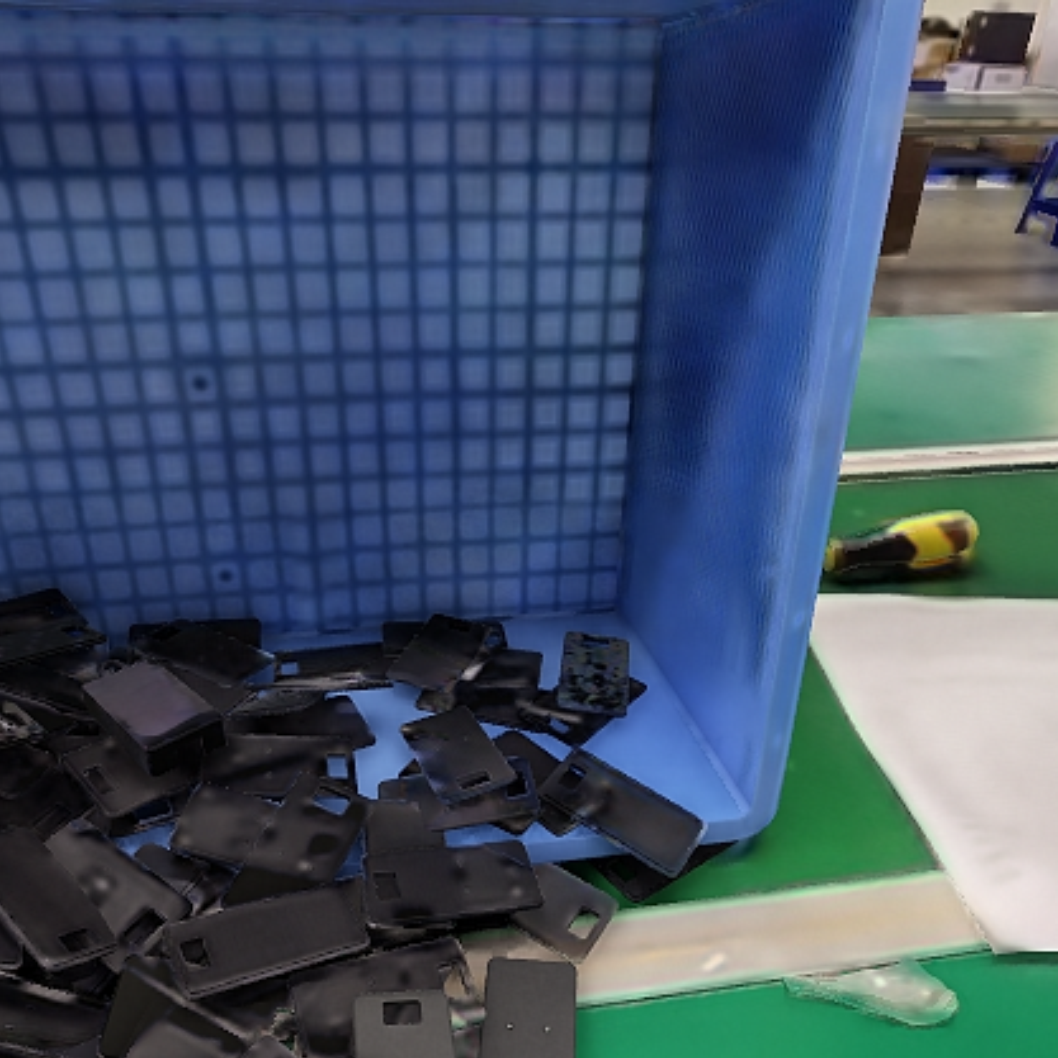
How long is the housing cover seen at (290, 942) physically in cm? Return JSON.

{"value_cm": 6.7}

